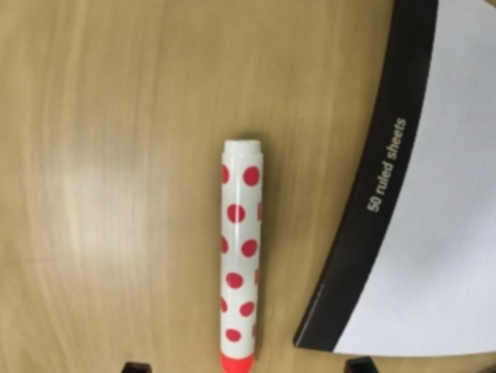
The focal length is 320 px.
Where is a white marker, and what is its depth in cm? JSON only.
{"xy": [243, 284], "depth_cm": 12.9}
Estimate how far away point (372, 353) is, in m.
0.145
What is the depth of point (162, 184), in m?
0.142
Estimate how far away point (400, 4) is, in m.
0.128
